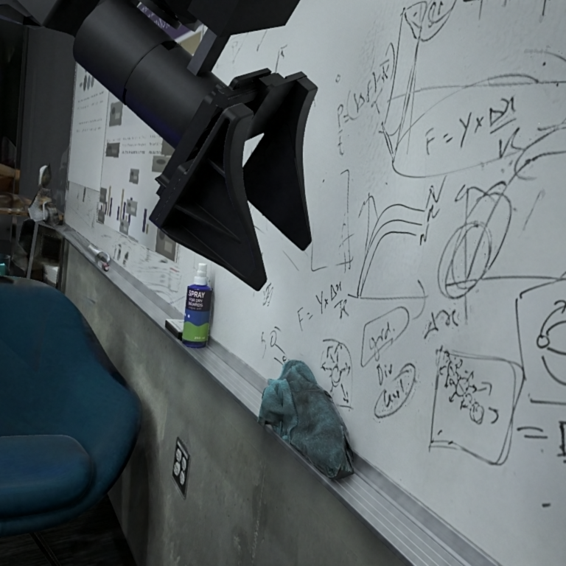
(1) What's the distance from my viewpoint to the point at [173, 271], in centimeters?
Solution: 177.5
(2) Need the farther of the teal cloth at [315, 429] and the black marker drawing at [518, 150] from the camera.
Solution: teal cloth
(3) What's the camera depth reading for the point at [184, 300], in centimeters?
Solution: 167.6
